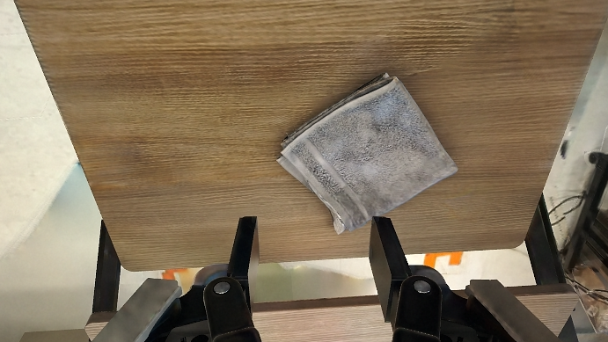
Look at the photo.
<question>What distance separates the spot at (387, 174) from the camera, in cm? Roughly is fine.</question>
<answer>52</answer>
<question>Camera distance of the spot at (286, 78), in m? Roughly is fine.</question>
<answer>0.47</answer>
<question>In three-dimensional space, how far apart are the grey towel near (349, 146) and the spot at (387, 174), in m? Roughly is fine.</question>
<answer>0.07</answer>
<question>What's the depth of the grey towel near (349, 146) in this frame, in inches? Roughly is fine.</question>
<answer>19</answer>
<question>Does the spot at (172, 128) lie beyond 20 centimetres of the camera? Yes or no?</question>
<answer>yes</answer>
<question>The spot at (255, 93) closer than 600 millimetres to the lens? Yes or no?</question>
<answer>yes</answer>
